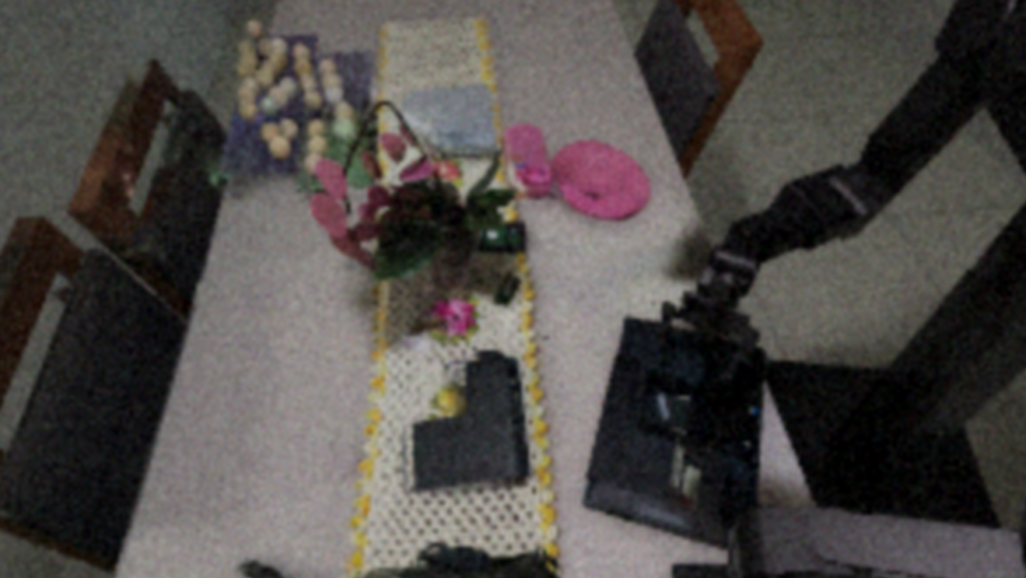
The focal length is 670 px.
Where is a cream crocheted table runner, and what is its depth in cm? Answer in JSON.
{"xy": [509, 516], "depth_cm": 97.4}
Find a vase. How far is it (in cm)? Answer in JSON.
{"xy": [446, 225], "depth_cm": 109.9}
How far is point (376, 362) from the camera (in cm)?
115.3
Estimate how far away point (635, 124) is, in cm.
157.5
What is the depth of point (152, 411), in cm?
120.4
